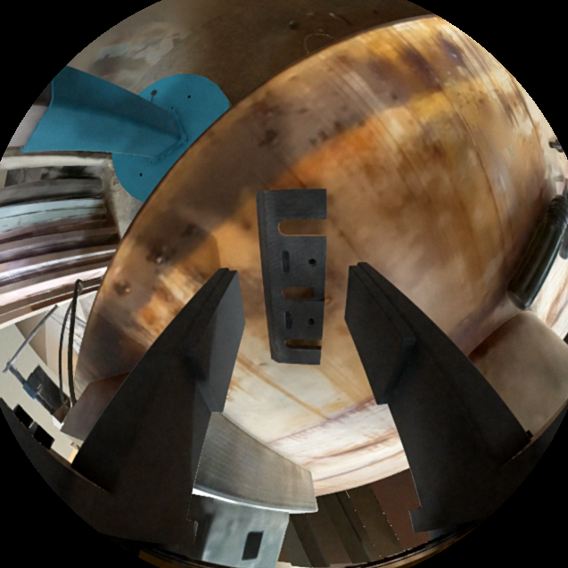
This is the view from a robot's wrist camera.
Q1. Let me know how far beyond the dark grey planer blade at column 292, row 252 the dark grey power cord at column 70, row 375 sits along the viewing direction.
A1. Roughly 0.054 m.

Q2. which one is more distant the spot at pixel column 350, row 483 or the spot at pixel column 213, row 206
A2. The spot at pixel column 350, row 483.

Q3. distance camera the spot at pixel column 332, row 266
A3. Roughly 0.089 m.

